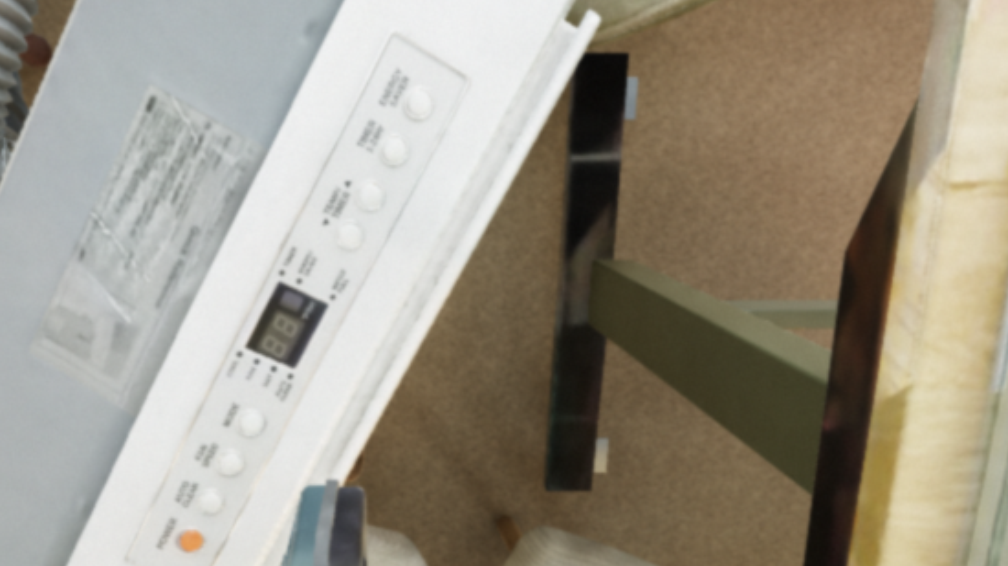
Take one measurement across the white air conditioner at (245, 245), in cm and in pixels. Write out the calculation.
Real span ≈ 24.1 cm
Edge pixels: (14, 146), (430, 325)
Span in pixels = √((430 − 14)² + (325 − 146)²) = 453 px
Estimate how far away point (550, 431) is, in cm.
128.6
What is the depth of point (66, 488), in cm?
49.2
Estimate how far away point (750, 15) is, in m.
1.244
